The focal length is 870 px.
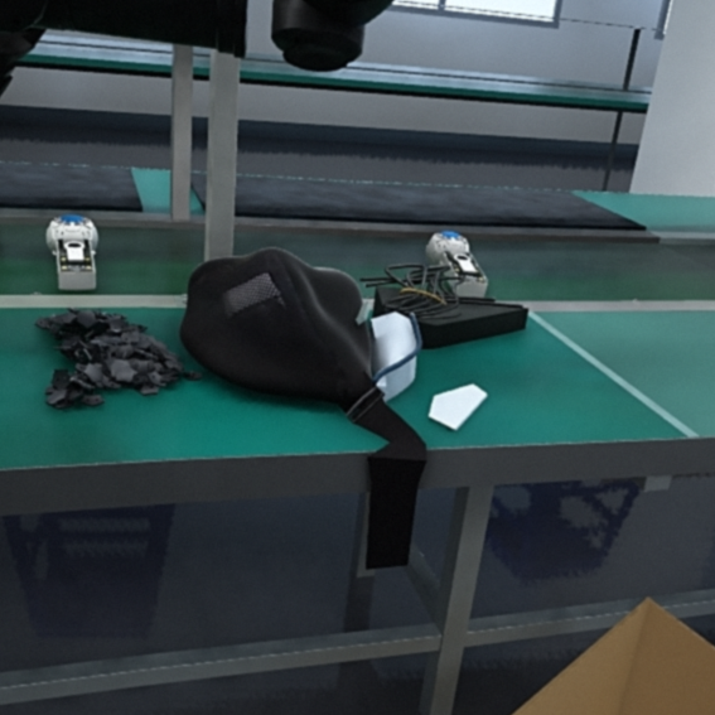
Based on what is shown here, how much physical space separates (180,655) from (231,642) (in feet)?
1.041

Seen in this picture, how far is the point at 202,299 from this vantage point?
0.890 metres

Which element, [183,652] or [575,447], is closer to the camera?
[575,447]

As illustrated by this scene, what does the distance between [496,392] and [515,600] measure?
0.971m

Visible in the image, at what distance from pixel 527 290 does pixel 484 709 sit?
0.707 metres

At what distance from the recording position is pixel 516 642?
1610mm

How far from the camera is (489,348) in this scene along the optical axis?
0.995 metres

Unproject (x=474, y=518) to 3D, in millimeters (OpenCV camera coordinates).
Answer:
(169, 232, 1252)

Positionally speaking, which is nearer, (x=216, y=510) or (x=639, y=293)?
(x=639, y=293)

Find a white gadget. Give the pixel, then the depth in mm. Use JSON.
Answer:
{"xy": [78, 238], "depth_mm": 1116}

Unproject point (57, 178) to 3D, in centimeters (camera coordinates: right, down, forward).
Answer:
(-51.6, -30.8, 149.3)

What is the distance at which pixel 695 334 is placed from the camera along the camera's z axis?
1.123 meters

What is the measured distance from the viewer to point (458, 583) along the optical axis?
129.3 cm

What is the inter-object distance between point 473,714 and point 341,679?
0.227 meters

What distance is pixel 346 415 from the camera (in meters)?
0.790

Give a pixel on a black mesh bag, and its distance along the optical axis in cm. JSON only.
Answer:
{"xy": [261, 336], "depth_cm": 80.8}

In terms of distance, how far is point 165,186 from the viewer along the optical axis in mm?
1571

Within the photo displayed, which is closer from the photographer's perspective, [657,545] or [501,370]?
[501,370]

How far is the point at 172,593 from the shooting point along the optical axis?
1.637 m
